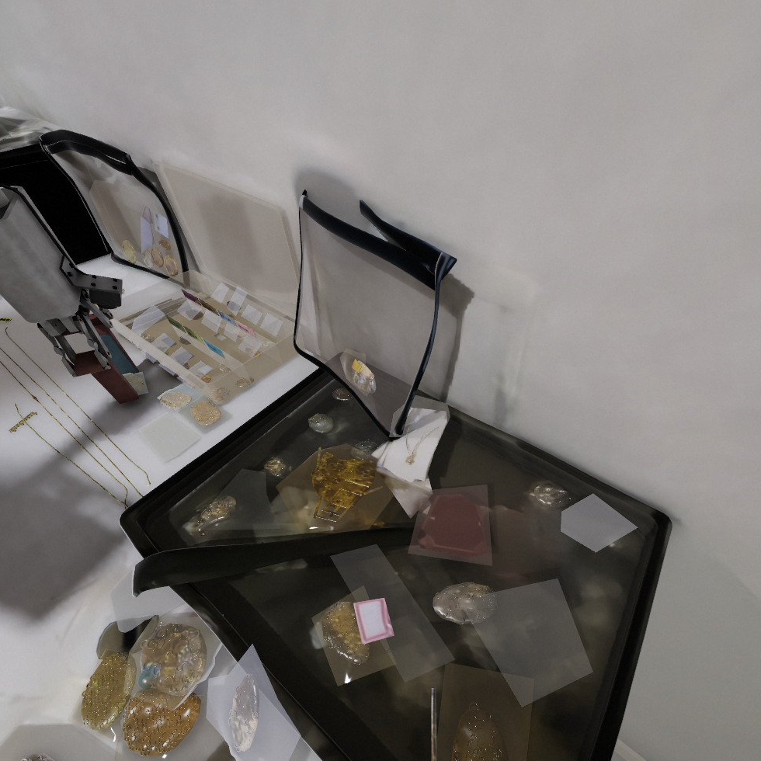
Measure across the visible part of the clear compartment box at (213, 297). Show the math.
True span ≈ 23.5 cm
Opposite edges: (187, 385), (245, 193)
Span in the image = √((245 - 187)² + (385 - 193)²) = 201 px
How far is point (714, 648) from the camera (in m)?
0.397
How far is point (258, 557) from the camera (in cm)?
27.8
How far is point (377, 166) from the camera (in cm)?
28.5
